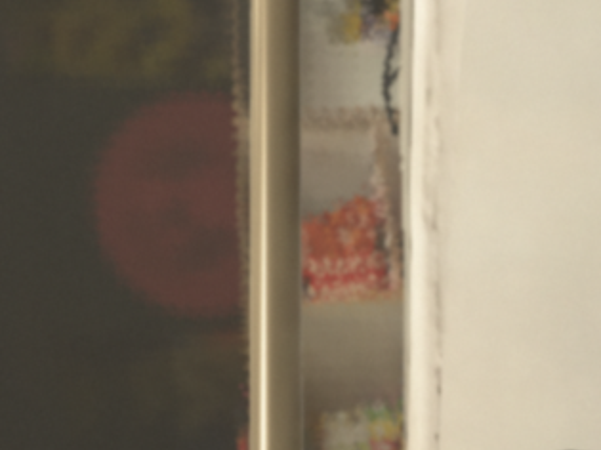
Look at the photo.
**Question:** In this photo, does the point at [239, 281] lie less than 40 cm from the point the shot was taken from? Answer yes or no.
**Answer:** No

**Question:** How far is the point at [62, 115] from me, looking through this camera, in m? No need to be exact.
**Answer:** The camera sees the point at [62, 115] at a depth of 0.80 m.

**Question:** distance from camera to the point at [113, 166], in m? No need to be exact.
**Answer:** The range from the camera to the point at [113, 166] is 0.82 m.

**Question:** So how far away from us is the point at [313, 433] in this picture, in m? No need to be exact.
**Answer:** The distance from the camera to the point at [313, 433] is 0.95 m.

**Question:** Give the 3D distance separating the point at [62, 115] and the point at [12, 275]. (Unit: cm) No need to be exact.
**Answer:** Measured point to point, the point at [62, 115] and the point at [12, 275] are 11 cm apart.

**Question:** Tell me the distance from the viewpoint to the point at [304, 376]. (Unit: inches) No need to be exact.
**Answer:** Measured from the camera, the point at [304, 376] is 36 in away.

